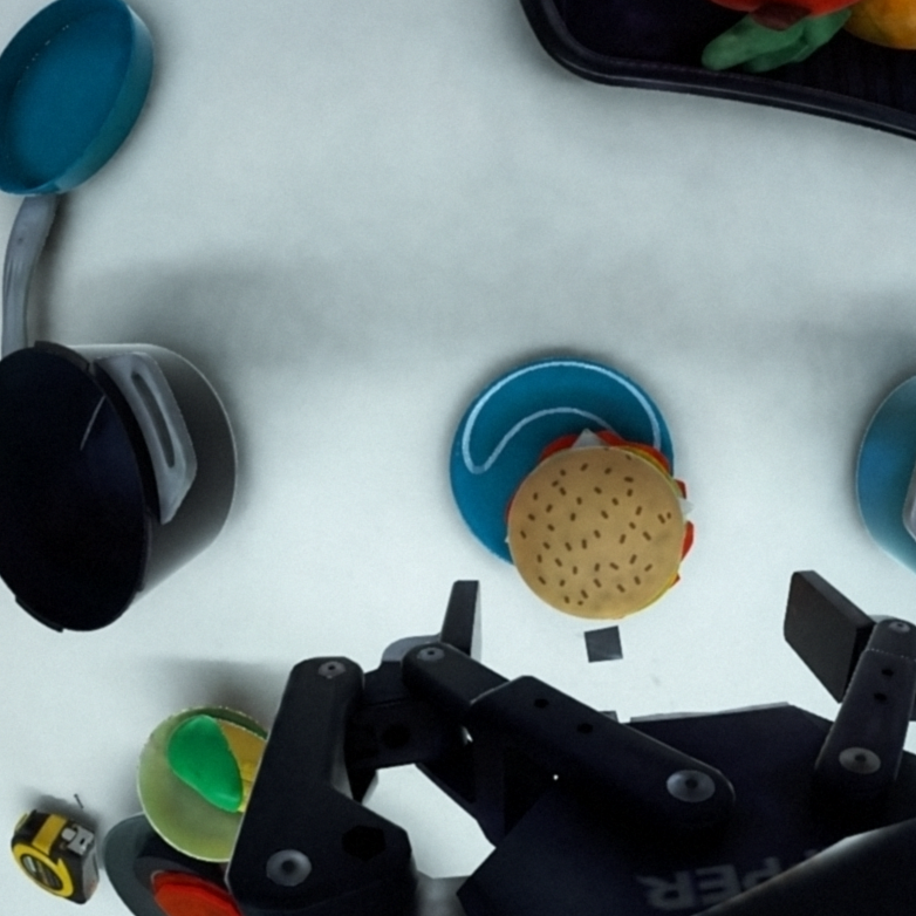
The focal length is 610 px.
I need the width of the toy hamburger at (x=606, y=490). Tell me briefly.
Answer: The width across the toy hamburger at (x=606, y=490) works out to 6.7cm.
